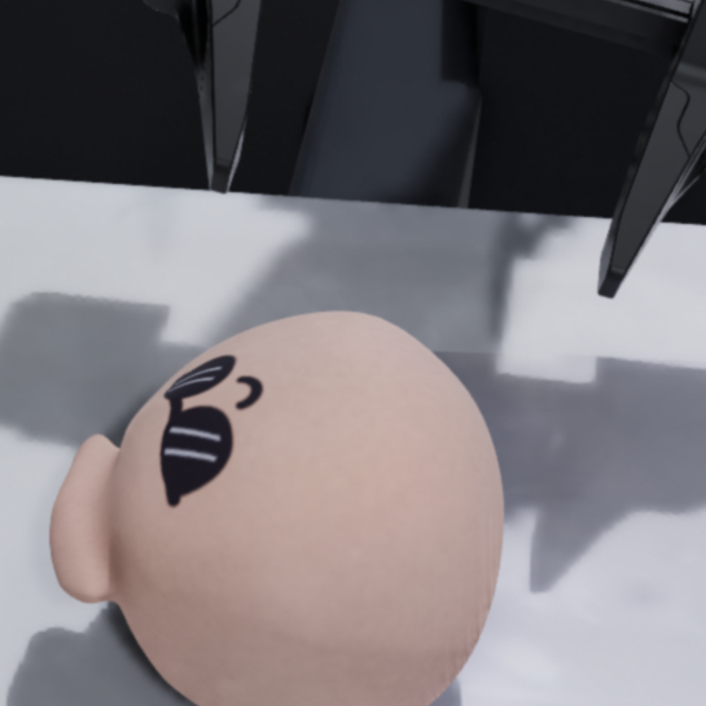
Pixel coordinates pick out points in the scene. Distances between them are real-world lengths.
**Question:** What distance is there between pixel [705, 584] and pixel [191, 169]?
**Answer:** 760 millimetres.

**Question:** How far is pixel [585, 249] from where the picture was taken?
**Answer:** 609 millimetres.

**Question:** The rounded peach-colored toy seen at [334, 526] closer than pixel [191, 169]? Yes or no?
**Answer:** Yes.

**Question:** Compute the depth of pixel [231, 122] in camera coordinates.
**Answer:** 462 millimetres.

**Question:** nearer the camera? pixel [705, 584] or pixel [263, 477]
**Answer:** Pixel [263, 477].

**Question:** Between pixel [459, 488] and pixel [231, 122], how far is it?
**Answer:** 106 millimetres.

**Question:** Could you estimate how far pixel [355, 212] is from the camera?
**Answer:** 616 millimetres.

